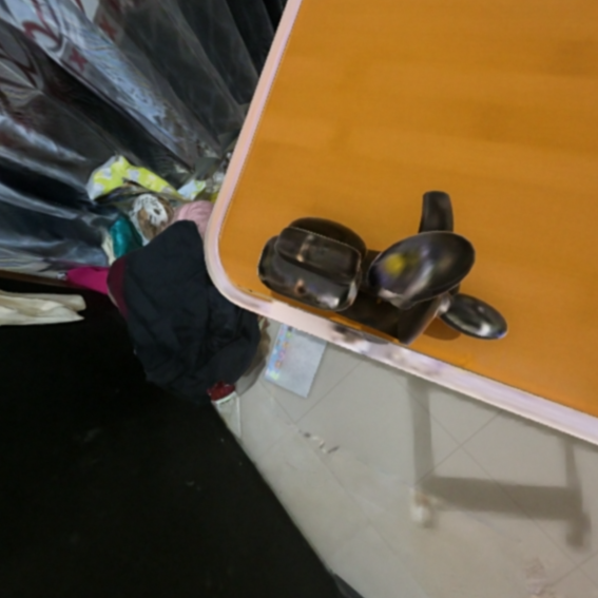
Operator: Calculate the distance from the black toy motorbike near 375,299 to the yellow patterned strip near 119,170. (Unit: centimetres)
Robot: The distance of the black toy motorbike near 375,299 from the yellow patterned strip near 119,170 is about 105.3 cm.
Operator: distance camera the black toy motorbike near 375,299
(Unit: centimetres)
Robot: The black toy motorbike near 375,299 appears at a camera distance of 11.3 cm.
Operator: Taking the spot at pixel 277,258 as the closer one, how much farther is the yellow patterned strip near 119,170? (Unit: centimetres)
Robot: The camera's distance to the yellow patterned strip near 119,170 is greater than its distance to the spot at pixel 277,258 by 72.5 cm.
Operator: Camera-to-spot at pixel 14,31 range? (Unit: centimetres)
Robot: The camera is separated from the spot at pixel 14,31 by 53.4 cm.
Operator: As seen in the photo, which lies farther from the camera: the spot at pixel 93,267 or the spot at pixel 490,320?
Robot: For the spot at pixel 93,267 versus the spot at pixel 490,320, the deeper object is the spot at pixel 93,267.
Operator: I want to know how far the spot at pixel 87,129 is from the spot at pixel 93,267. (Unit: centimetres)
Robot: The segment joining the spot at pixel 87,129 and the spot at pixel 93,267 has a length of 52.7 cm.
